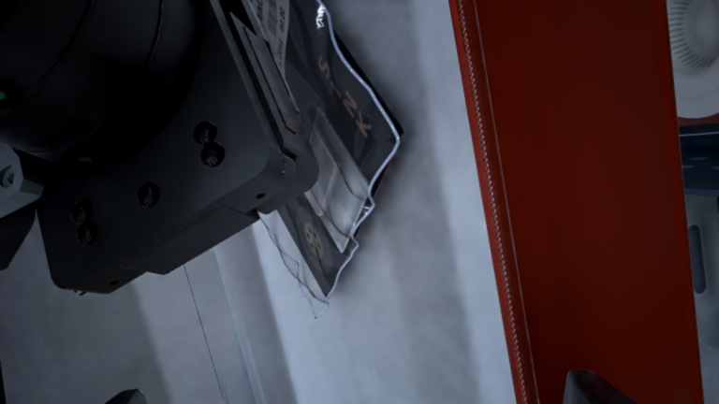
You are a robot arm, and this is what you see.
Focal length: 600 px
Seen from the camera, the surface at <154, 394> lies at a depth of 60 cm.
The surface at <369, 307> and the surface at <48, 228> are 15 cm apart.
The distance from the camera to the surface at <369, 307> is 27 cm.
